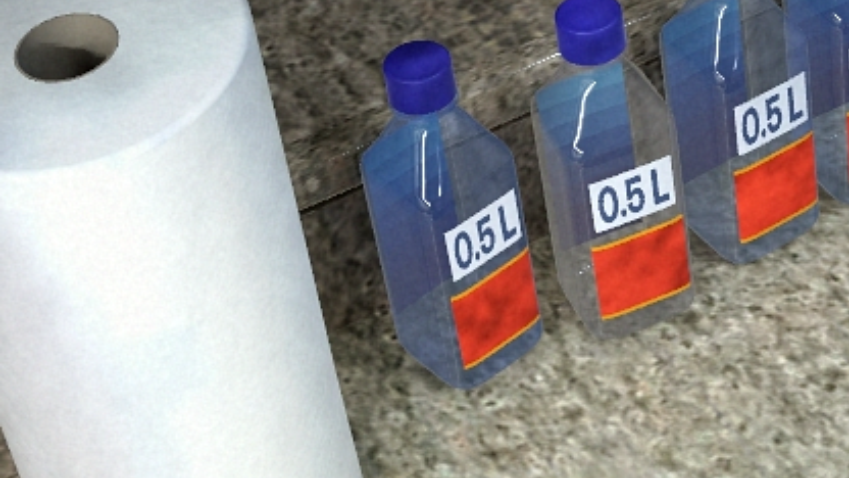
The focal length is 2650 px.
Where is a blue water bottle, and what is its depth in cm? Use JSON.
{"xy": [470, 272], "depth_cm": 121.8}
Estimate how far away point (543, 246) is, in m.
1.336
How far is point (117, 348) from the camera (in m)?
1.033
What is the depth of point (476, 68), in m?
1.259
